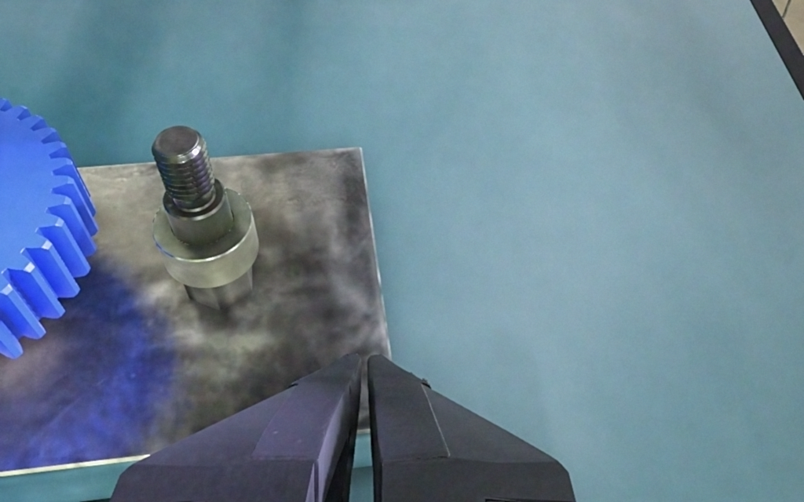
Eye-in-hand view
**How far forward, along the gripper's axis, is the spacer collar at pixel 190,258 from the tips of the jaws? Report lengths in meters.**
Around 0.019 m to go.

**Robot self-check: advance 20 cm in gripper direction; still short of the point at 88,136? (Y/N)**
N

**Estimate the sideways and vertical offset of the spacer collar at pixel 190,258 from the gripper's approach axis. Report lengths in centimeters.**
Aligning the claw with the spacer collar at pixel 190,258 in the end effector's frame takes 4.2 cm to the left and 2.3 cm up.

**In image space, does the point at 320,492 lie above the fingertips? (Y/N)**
N.

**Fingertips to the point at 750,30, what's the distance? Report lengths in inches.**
10.6 in, roughly.

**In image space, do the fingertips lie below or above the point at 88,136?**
The fingertips appear below the point at 88,136 in the photo.

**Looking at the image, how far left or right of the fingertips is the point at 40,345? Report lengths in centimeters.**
That's 8.6 cm to the left.

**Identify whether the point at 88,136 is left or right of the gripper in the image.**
Left!

